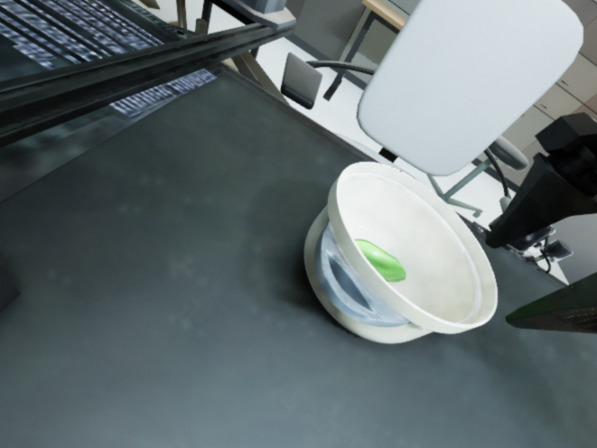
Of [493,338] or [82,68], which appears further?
[493,338]

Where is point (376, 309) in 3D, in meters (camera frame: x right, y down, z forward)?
(0.035, 0.039, 0.117)

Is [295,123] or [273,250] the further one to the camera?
[295,123]

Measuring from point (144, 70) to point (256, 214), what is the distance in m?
0.15

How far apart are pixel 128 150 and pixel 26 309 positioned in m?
0.11

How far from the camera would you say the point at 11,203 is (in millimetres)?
126

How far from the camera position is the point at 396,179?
0.656 ft

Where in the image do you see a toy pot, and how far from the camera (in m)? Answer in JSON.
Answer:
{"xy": [376, 306], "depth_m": 0.118}

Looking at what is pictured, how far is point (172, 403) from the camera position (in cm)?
10.6

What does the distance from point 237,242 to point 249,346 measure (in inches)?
2.53

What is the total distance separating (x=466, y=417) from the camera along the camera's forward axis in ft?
0.54

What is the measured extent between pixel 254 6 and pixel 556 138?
0.41 m

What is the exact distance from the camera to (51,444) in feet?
0.28

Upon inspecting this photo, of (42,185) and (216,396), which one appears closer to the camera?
(216,396)

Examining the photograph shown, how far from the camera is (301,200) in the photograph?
0.734ft

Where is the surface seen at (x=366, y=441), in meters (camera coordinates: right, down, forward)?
(0.034, 0.111, 0.130)

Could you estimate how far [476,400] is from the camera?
176mm

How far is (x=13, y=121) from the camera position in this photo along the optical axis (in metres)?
0.15
